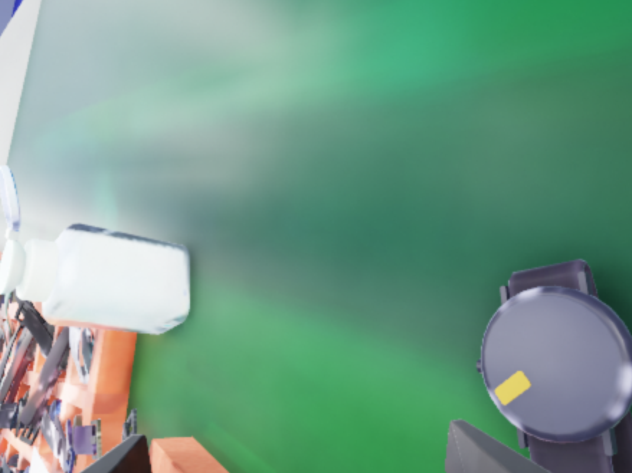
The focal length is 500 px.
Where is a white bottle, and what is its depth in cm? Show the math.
Location: (51, 273)
Edge pixels: (55, 324), (99, 227)
Span in the image = sqrt((99 - 55)^2 + (324 - 227)^2) = 107 px
Actual span ≈ 7.2 cm
Depth = focal length * actual span / span in the image = 500 * 7.2 / 107 = 33.6 cm
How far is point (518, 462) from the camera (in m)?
0.085
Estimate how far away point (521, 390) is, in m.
0.151
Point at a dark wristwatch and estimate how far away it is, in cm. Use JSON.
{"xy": [572, 423], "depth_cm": 13.9}
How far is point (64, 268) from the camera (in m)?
0.323
